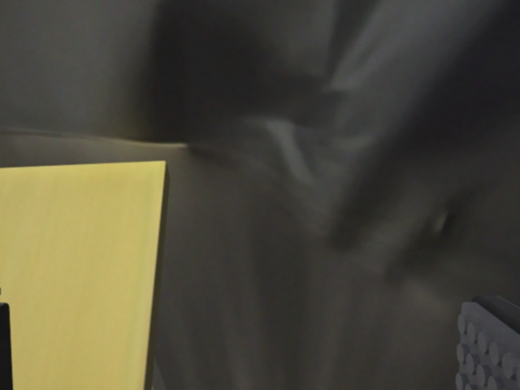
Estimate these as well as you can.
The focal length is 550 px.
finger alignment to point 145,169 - left 10 cm; up 1 cm
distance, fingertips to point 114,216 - 39 cm
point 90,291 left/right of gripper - left
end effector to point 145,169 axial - 41 cm
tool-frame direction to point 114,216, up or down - down
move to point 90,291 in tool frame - left 13 cm; down 8 cm; forward 32 cm
